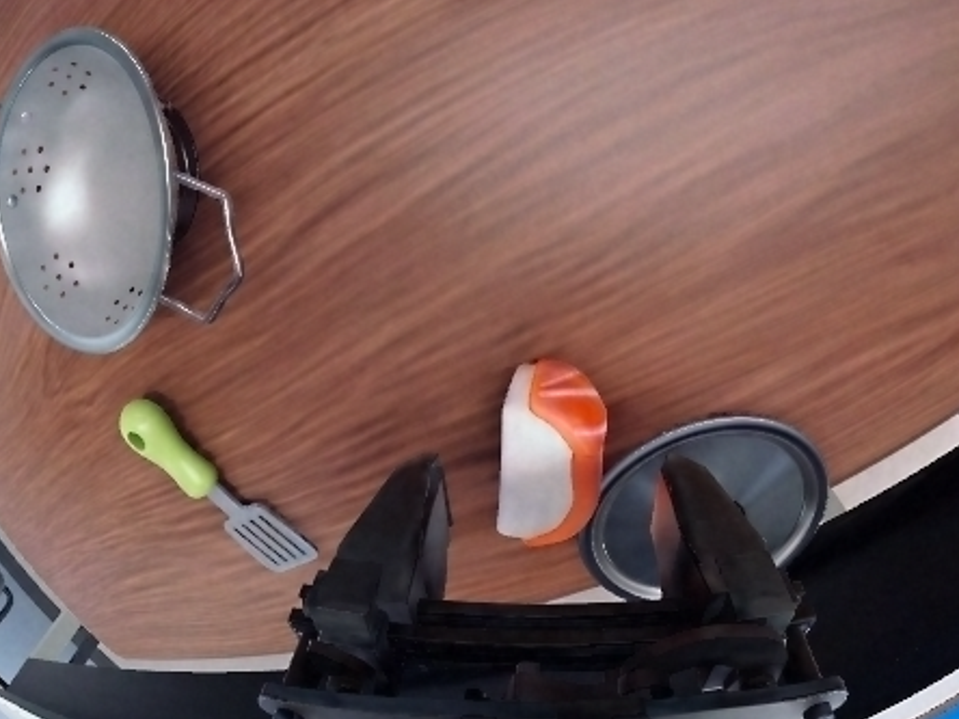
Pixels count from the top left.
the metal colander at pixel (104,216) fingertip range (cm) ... 17.2
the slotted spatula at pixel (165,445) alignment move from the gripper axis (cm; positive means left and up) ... [14.5, -1.5]
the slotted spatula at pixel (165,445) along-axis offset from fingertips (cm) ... 2.7
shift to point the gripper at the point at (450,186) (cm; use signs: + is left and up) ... [2.8, 6.9]
